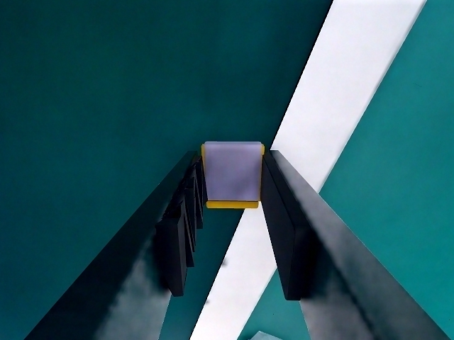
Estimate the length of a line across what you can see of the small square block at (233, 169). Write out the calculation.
Actual size ≈ 2.8 cm
Edges: (233, 141), (233, 208)
Size in pixels = 208 - 141 = 67 px
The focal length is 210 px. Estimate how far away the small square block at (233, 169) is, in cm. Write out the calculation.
Depth = focal length · actual size / size in pixels = 210 · 2.8 / 67 = 8.8 cm
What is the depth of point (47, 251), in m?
0.149
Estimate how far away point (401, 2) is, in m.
0.088
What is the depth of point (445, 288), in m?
0.150
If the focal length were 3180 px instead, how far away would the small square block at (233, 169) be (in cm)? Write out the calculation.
Depth = focal length · actual size / size in pixels = 3180 · 2.8 / 67 = 132.9 cm
